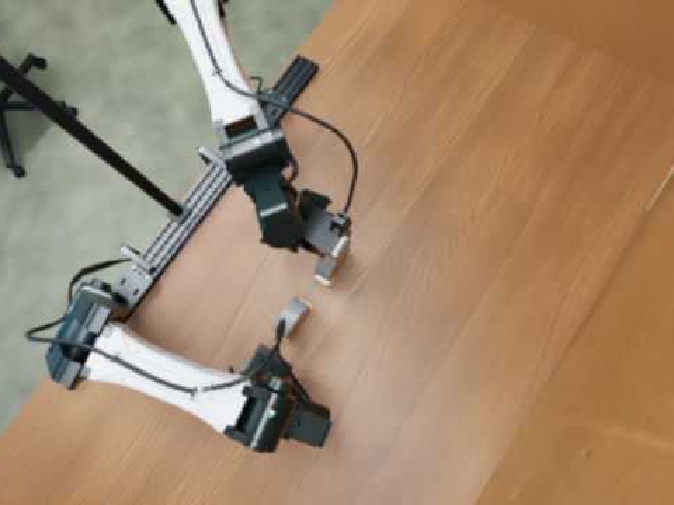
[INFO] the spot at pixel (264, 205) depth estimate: 520mm
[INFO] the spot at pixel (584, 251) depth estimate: 847mm
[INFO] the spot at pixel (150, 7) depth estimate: 2020mm
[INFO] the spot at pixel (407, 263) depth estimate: 859mm
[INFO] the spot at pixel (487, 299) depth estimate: 832mm
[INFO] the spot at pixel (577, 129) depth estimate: 914mm
